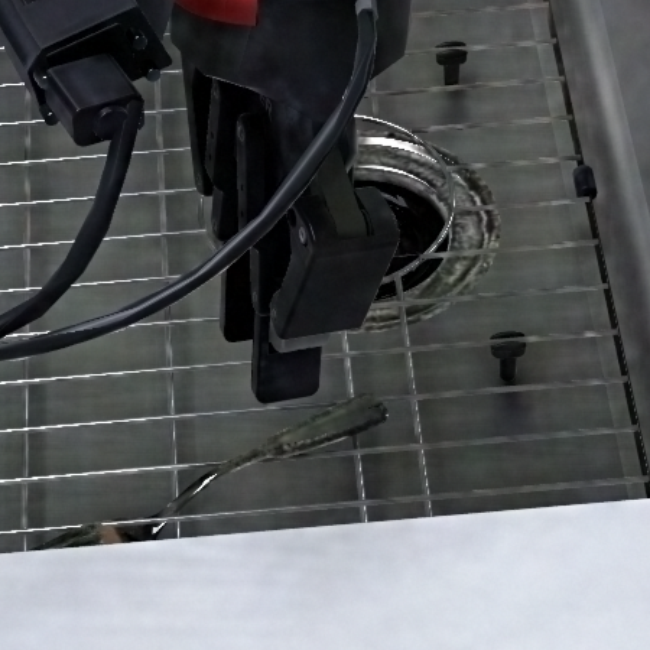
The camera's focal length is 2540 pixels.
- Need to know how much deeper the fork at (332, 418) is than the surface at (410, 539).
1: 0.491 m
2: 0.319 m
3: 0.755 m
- 2
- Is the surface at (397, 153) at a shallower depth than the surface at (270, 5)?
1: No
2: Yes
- 1
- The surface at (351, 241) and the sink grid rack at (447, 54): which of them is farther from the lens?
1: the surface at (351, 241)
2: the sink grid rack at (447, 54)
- 2
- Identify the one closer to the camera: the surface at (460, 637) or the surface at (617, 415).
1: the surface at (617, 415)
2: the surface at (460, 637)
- 2
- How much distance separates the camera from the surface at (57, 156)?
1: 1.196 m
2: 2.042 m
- 1
